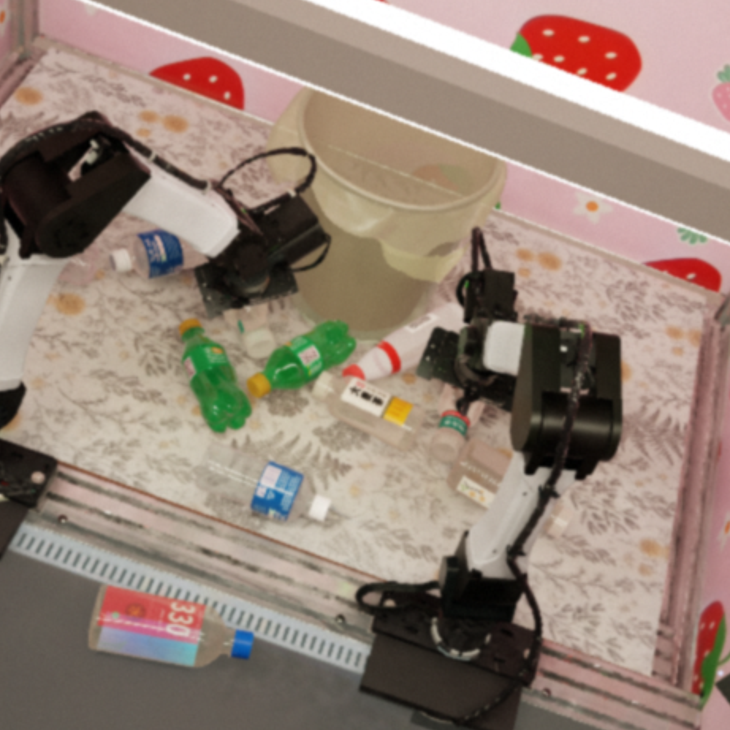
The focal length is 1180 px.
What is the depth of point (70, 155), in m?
1.16
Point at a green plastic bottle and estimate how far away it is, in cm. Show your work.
Pixel: (220, 388)
Edges: (191, 389), (234, 369)
Size in the image = sqrt((234 - 191)^2 + (389 - 369)^2) = 47 px
Actual size: about 5.9 cm
Depth = focal length * actual size / size in the image = 1180 * 5.9 / 47 = 148.1 cm
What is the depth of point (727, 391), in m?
1.81
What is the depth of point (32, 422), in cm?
144.1
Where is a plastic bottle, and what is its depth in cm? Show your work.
Pixel: (130, 629)
Edges: (91, 615), (232, 643)
Size in the image = sqrt((232 - 91)^2 + (643 - 615)^2) = 144 px
Actual size: about 15.2 cm
Depth = focal length * actual size / size in the image = 1180 * 15.2 / 144 = 124.6 cm
